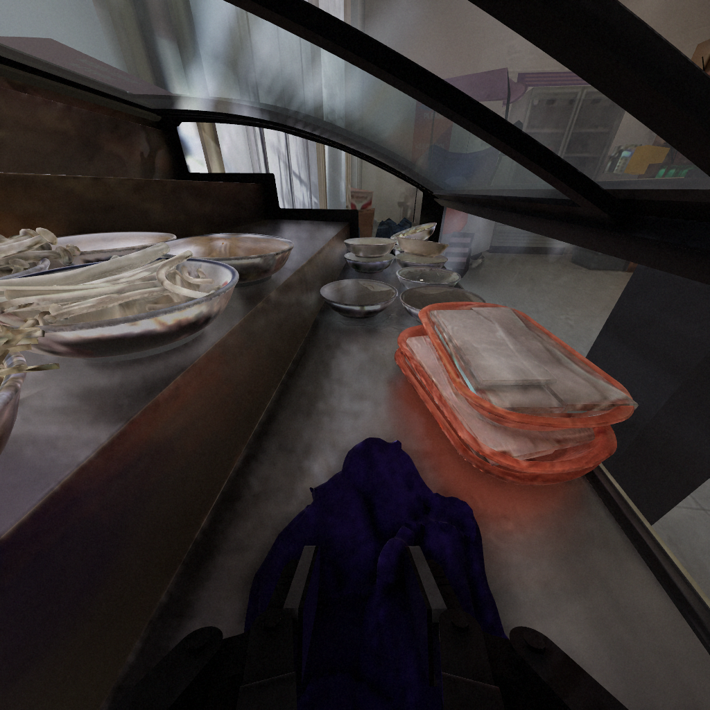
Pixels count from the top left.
In the left-right direction, the loose white mushrooms seen at (11,250) is displaced from the claw by 23.3 centimeters to the left.
The hand-frame displacement from the fingertips to the food display counter seen at (442,132) is 7.0 centimeters to the right, 29.5 centimeters up and 7.0 centimeters forward.
The approach-axis offset between the TCP and the loose white mushrooms seen at (11,250) is 3.9 centimeters.
